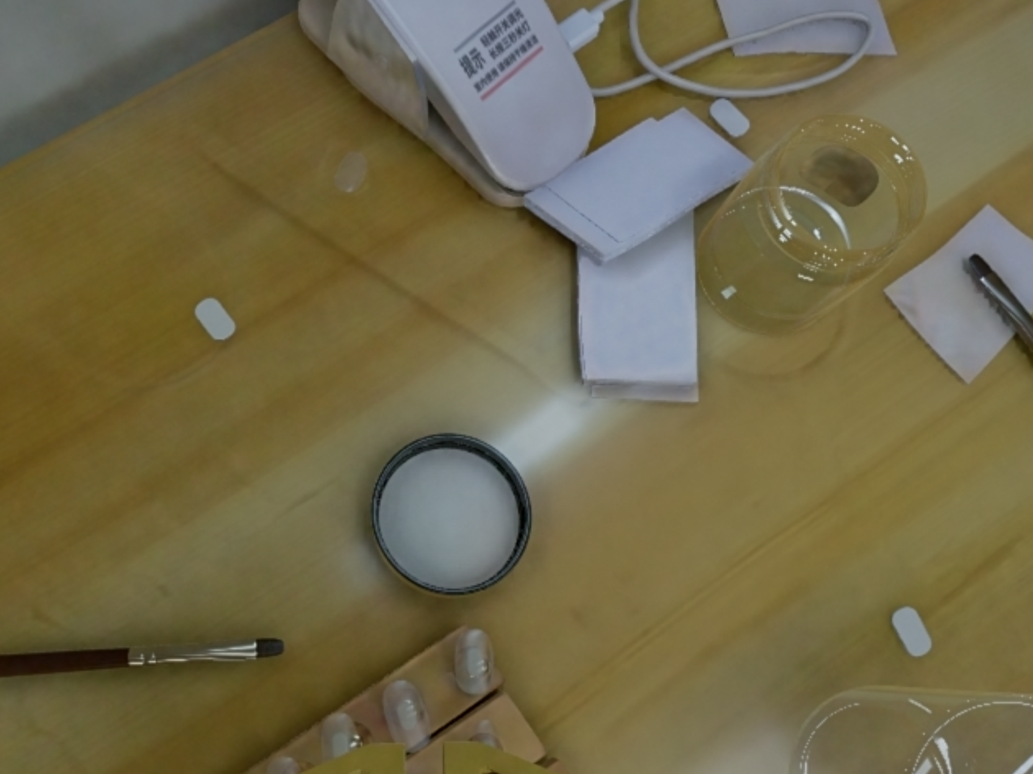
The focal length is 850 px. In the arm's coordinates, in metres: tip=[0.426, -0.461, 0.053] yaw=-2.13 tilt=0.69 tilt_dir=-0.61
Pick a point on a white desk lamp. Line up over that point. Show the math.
White desk lamp: at (453, 36)
Going straight down, the gripper lands at: (397, 704)
Gap right in the picture ~ 0.017 m
Gap up in the picture ~ 0.197 m
Picture right, in the arm's axes = (cos(yaw), sin(yaw)) = (cos(-2.13), sin(-2.13)) = (-0.531, -0.848)
Picture up, in the arm's axes = (-sin(yaw), cos(yaw)) = (0.848, -0.531)
Move = gap right * picture right + gap up * picture up = 0.017 * (-0.531, -0.848) + 0.197 * (0.848, -0.531) = (0.158, -0.119) m
Target = tip + move = (0.426, -0.461) + (0.158, -0.119) = (0.584, -0.580) m
Length of the move = sqrt(0.158**2 + (-0.119)**2) = 0.198 m
Lined up before the move (within 0.02 m)? 0.198 >= 0.02, so no
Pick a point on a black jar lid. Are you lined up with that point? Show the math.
Black jar lid: at (473, 520)
Going straight down, the gripper lands at: (397, 704)
Gap right in the picture ~ 0.025 m
Gap up in the picture ~ 0.054 m
Picture right, in the arm's axes = (cos(yaw), sin(yaw)) = (cos(-2.13), sin(-2.13)) = (-0.531, -0.848)
Picture up, in the arm's axes = (-sin(yaw), cos(yaw)) = (0.848, -0.531)
Move = gap right * picture right + gap up * picture up = 0.025 * (-0.531, -0.848) + 0.054 * (0.848, -0.531) = (0.033, -0.050) m
Target = tip + move = (0.426, -0.461) + (0.033, -0.050) = (0.459, -0.511) m
Length of the move = sqrt(0.033**2 + (-0.050)**2) = 0.060 m
Lined up (within 0.02 m)? 0.060 >= 0.02, so no
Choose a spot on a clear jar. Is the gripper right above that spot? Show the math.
Clear jar: at (820, 182)
Going straight down, the gripper lands at: (397, 704)
Gap right in the picture ~ 0.138 m
Gap up in the picture ~ 0.163 m
Picture right, in the arm's axes = (cos(yaw), sin(yaw)) = (cos(-2.13), sin(-2.13)) = (-0.531, -0.848)
Picture up, in the arm's axes = (-sin(yaw), cos(yaw)) = (0.848, -0.531)
Move = gap right * picture right + gap up * picture up = 0.138 * (-0.531, -0.848) + 0.163 * (0.848, -0.531) = (0.065, -0.204) m
Target = tip + move = (0.426, -0.461) + (0.065, -0.204) = (0.491, -0.665) m
Length of the move = sqrt(0.065**2 + (-0.204)**2) = 0.214 m
Lined up (within 0.02 m)? 0.214 >= 0.02, so no
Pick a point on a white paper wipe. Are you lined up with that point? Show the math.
White paper wipe: at (935, 287)
Going straight down, the gripper lands at: (397, 704)
Gap right in the picture ~ 0.183 m
Gap up in the picture ~ 0.135 m
Picture right, in the arm's axes = (cos(yaw), sin(yaw)) = (cos(-2.13), sin(-2.13)) = (-0.531, -0.848)
Picture up, in the arm's axes = (-sin(yaw), cos(yaw)) = (0.848, -0.531)
Move = gap right * picture right + gap up * picture up = 0.183 * (-0.531, -0.848) + 0.135 * (0.848, -0.531) = (0.017, -0.227) m
Target = tip + move = (0.426, -0.461) + (0.017, -0.227) = (0.443, -0.688) m
Length of the move = sqrt(0.017**2 + (-0.227)**2) = 0.228 m
Lined up (within 0.02 m)? 0.228 >= 0.02, so no
